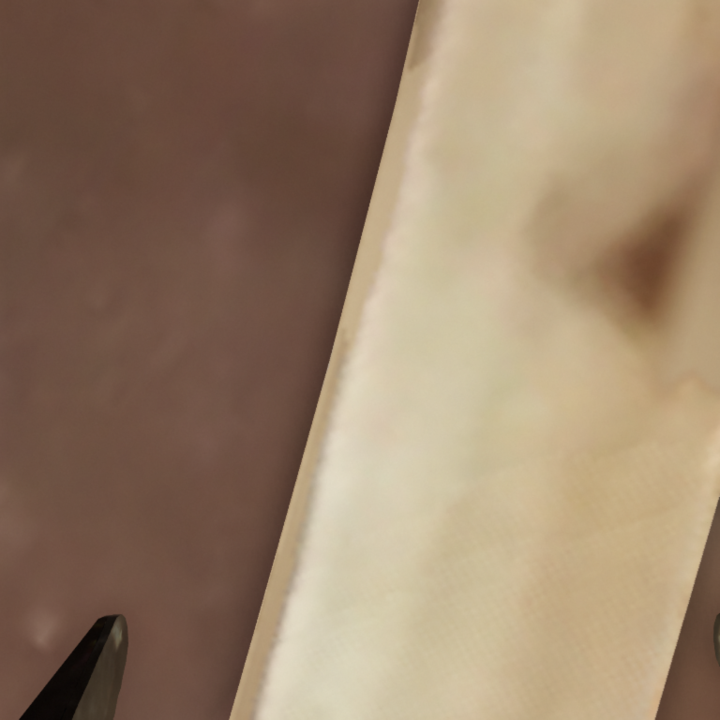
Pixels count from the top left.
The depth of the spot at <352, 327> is 0.12 m.
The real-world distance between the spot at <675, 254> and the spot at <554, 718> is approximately 0.07 m.
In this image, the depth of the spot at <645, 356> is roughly 0.12 m.
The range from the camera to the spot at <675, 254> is 0.11 m.
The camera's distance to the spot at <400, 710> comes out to 0.12 m.
